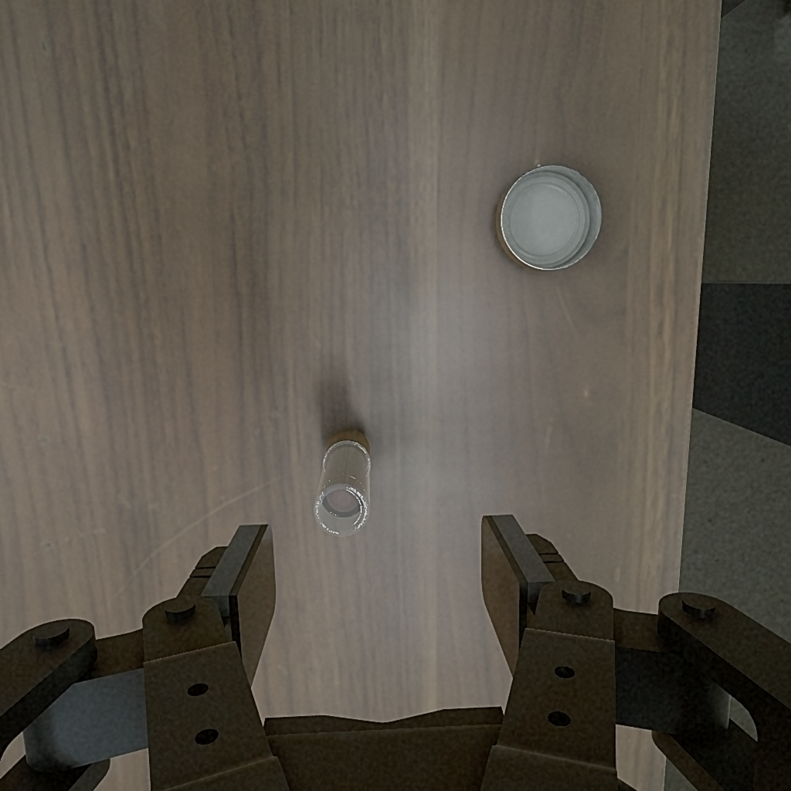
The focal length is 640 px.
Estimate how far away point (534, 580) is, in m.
0.117
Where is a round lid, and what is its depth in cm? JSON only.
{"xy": [527, 219], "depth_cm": 25.4}
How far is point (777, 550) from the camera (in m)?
1.237
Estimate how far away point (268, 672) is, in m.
0.285
